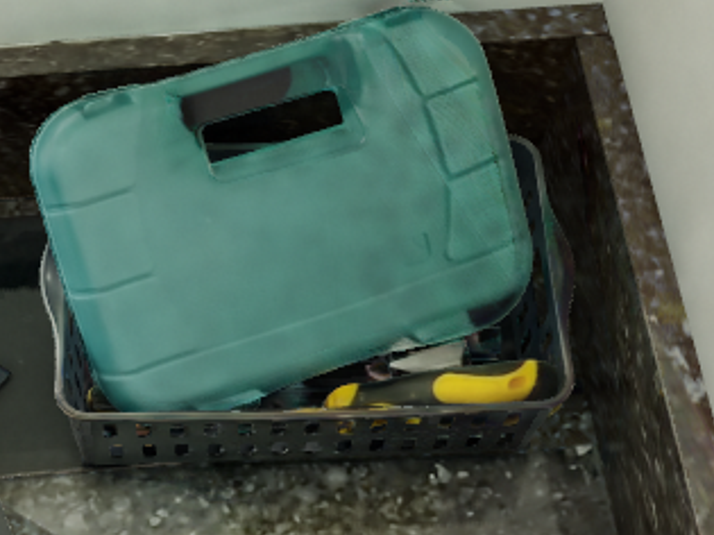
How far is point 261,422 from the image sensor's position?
29.04 inches

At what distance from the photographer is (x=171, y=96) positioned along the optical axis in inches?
28.82

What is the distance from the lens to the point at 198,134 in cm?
74.2

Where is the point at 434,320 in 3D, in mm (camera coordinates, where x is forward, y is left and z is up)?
(768, -39, -28)

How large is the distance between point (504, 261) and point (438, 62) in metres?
0.107

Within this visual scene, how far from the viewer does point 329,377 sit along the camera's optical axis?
2.652 ft

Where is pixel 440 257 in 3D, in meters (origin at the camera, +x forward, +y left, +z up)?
(0.767, -0.042, 0.005)

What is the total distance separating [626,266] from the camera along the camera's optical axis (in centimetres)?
75.3

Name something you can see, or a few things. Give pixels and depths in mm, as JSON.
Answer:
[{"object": "dark grey plastic basket", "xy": [300, 445], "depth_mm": 776}, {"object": "teal tool case", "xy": [295, 250], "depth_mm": 746}]

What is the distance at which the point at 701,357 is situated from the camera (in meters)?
0.717

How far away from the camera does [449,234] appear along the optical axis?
768mm

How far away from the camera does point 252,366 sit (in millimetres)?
744

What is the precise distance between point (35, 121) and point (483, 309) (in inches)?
10.47

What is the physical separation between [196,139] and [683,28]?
0.237m
